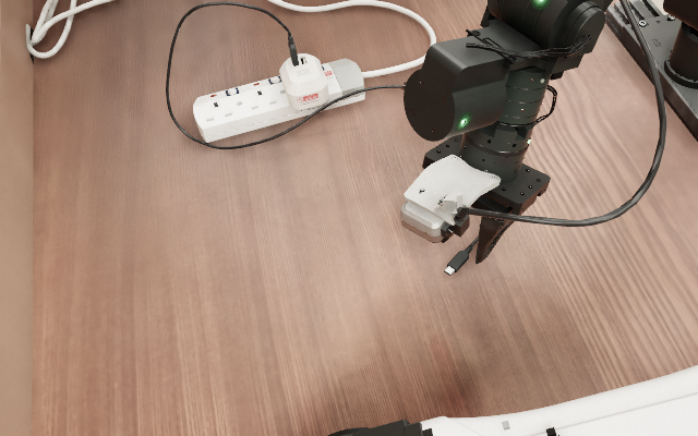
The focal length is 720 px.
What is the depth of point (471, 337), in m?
0.684
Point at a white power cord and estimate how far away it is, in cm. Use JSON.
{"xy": [52, 50], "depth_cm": 98.3}
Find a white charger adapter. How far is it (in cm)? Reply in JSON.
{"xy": [313, 82], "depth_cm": 83.3}
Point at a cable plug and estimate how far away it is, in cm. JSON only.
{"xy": [462, 255], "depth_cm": 73.3}
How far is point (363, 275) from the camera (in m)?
0.736
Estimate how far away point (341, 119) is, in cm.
87.4
